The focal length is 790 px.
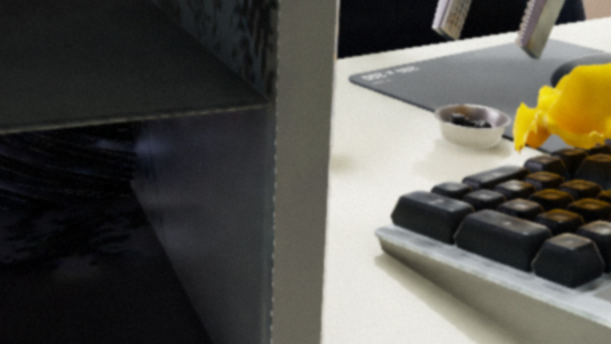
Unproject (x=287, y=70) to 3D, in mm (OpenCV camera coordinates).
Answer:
(-4, -23, 176)

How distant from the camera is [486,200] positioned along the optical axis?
1.047ft

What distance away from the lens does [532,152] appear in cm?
44.8

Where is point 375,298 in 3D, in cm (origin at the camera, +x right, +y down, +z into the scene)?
(2.7, 4.7, 30.2)

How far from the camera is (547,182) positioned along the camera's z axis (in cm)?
33.9

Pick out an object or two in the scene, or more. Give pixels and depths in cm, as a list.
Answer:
- small bowl (488, 115): 47.1 cm

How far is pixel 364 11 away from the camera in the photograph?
69.7 centimetres

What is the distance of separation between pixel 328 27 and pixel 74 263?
161 millimetres

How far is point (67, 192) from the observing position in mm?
341

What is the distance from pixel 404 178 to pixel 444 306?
0.12 m

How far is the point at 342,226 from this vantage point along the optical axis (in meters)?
0.36

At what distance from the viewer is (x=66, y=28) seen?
233 mm

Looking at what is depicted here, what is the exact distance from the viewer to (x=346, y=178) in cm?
40.6
